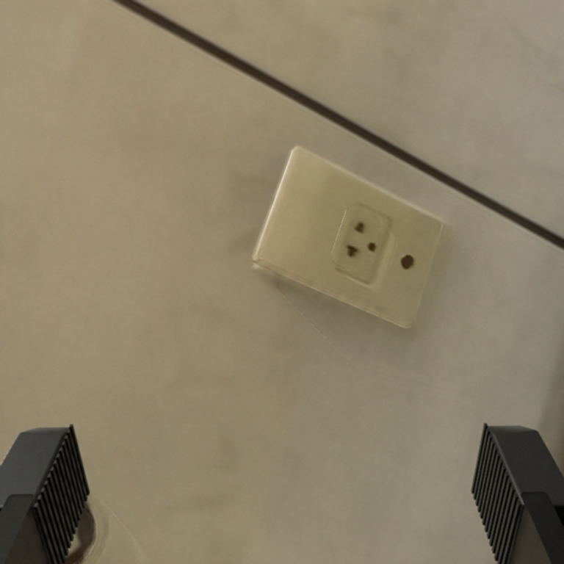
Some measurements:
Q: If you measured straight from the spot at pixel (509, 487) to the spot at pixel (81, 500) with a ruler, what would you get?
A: 7.3 cm.
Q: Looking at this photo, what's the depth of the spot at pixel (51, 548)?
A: 9.3 cm.
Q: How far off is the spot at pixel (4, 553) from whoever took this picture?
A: 8.1 cm.
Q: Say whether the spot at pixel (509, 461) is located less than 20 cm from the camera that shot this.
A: Yes.
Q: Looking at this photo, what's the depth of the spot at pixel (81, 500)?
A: 10.7 cm.
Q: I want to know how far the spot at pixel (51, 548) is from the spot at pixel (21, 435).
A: 1.9 cm.
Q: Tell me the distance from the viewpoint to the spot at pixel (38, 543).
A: 9.0 cm.
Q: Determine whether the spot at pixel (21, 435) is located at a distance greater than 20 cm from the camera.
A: No.
